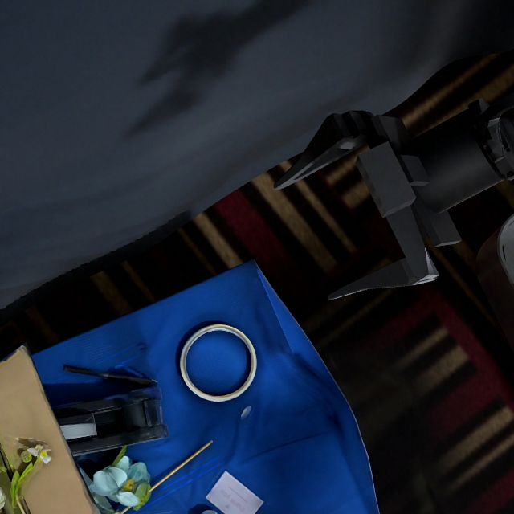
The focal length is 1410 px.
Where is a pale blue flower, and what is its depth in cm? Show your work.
Pixel: (119, 481)
Opposite edges: (108, 466), (145, 503)
Apparent span = sqrt((145 - 108)^2 + (503 - 466)^2) = 52 px
Real span ≈ 6.1 cm
Depth = focal length * real span / apparent span = 1410 * 6.1 / 52 = 165.4 cm
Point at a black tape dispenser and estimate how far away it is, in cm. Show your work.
Pixel: (121, 422)
Opposite edges: (106, 396), (116, 448)
Apparent span = sqrt((116 - 106)^2 + (448 - 396)^2) = 53 px
Real span ≈ 6.0 cm
Depth = focal length * real span / apparent span = 1410 * 6.0 / 53 = 159.6 cm
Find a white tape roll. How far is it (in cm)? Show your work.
Pixel: (246, 342)
Opposite edges: (191, 335), (245, 390)
Apparent span = sqrt((245 - 191)^2 + (390 - 335)^2) = 77 px
Real span ≈ 9.1 cm
Depth = focal length * real span / apparent span = 1410 * 9.1 / 77 = 166.6 cm
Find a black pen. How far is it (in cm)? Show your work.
Pixel: (86, 373)
Opposite edges: (65, 369), (151, 382)
Apparent span = sqrt((151 - 65)^2 + (382 - 369)^2) = 87 px
Real span ≈ 10.4 cm
Depth = focal length * real span / apparent span = 1410 * 10.4 / 87 = 168.6 cm
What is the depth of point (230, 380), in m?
1.673
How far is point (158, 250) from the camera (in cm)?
198.7
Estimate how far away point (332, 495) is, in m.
1.653
